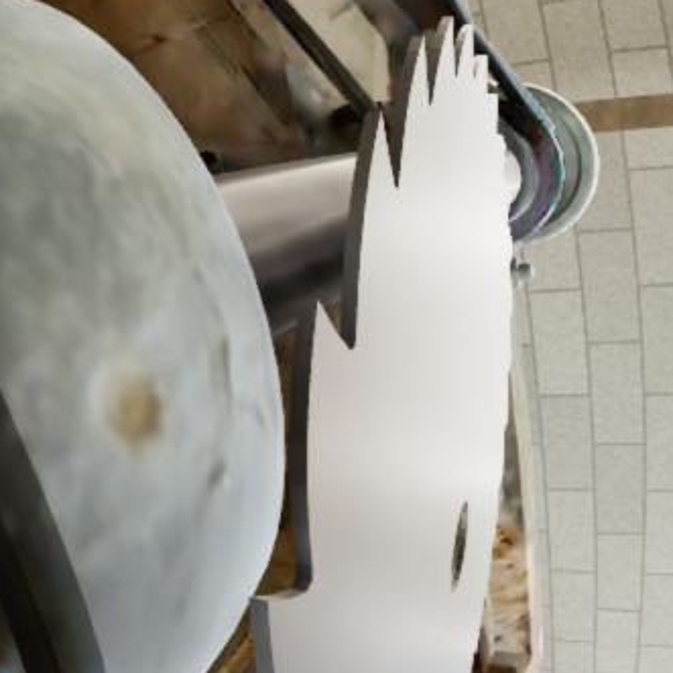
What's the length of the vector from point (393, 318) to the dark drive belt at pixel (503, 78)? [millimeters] 254mm
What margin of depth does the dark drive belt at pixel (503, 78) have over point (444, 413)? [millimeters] 158mm
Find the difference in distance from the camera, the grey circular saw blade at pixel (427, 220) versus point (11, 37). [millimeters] 78mm
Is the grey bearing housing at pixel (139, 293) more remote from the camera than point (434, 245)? nope
